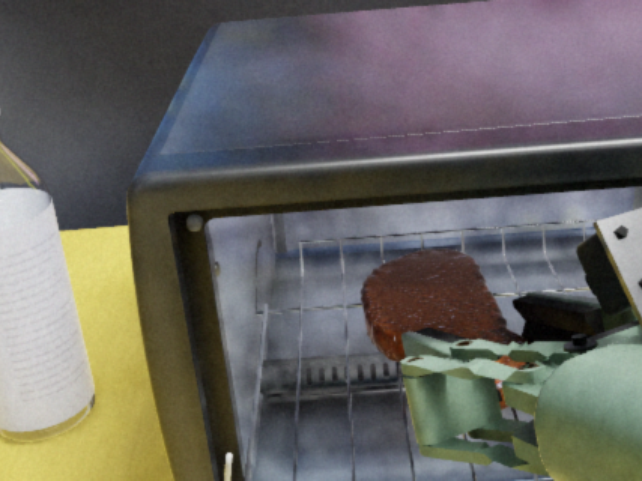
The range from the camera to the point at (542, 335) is 14.0 inches.
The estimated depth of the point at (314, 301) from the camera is 20.5 inches.
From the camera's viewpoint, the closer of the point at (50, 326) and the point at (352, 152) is the point at (352, 152).
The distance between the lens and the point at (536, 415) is 9.3 inches.
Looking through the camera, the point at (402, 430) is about 15.8 inches away.
